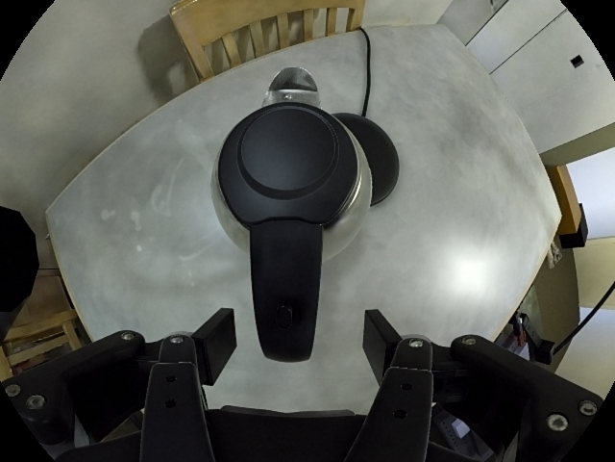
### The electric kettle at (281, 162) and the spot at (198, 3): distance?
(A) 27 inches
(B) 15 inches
(B) 15 inches

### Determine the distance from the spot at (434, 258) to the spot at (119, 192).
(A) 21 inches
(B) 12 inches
(A) 21 inches

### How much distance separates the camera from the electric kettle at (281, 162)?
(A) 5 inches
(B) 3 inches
(A) 5 inches

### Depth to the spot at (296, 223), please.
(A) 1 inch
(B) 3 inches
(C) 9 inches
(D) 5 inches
(D) 5 inches

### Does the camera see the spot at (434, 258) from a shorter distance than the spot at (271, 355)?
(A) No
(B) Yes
(A) No

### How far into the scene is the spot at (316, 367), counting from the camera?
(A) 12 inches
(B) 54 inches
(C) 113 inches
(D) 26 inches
(A) 12 inches

